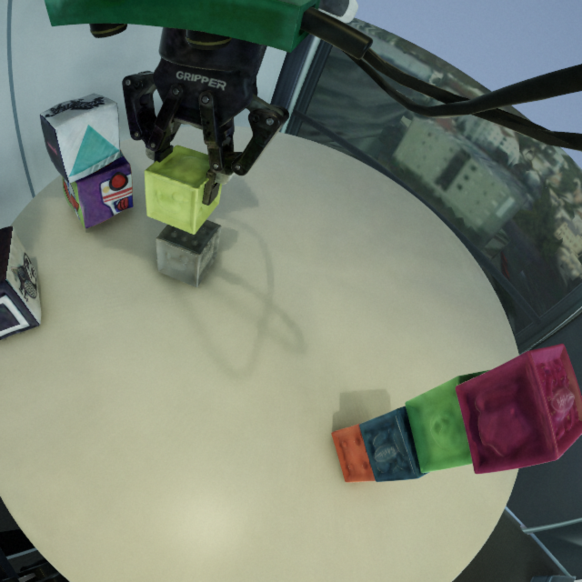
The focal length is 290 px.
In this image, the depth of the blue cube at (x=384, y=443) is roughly 20 cm.
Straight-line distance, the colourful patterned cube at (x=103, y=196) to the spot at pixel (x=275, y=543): 42 cm.
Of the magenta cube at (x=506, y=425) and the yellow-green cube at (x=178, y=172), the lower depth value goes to the magenta cube.
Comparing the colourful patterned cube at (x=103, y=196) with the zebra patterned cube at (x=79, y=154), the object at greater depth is the colourful patterned cube.
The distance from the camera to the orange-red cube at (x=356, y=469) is 23 cm.
